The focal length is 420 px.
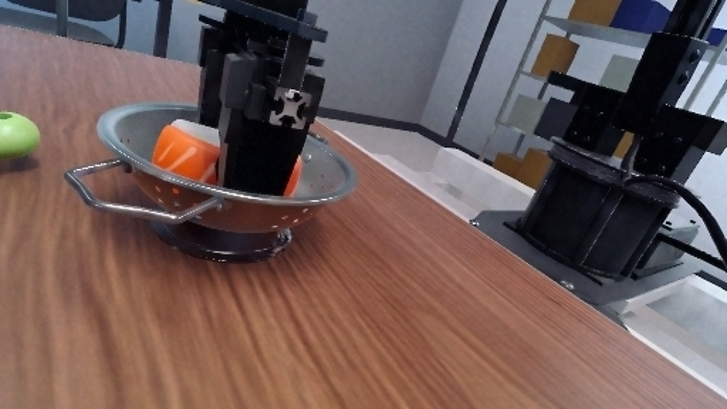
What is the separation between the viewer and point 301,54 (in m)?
0.11

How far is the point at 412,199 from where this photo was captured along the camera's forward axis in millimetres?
291

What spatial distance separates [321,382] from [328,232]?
95 millimetres

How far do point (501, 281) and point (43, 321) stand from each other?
18.7cm

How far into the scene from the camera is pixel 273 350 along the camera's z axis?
0.13 metres

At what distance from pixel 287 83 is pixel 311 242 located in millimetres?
92

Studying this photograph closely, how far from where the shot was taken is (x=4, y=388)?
0.302 ft

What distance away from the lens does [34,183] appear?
16.8cm

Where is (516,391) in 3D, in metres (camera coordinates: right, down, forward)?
(0.052, 0.063, 0.142)

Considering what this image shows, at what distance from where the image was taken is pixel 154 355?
0.365ft

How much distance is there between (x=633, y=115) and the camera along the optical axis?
0.970 ft

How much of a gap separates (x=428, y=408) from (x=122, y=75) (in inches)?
14.30

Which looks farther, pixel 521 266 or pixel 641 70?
pixel 641 70

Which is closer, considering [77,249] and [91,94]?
[77,249]

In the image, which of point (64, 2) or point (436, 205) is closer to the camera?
point (436, 205)

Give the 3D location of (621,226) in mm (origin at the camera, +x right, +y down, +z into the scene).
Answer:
(177, 15, 288)

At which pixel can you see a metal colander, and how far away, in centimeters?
[223, 210], 13.2 centimeters

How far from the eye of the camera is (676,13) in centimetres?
27.2
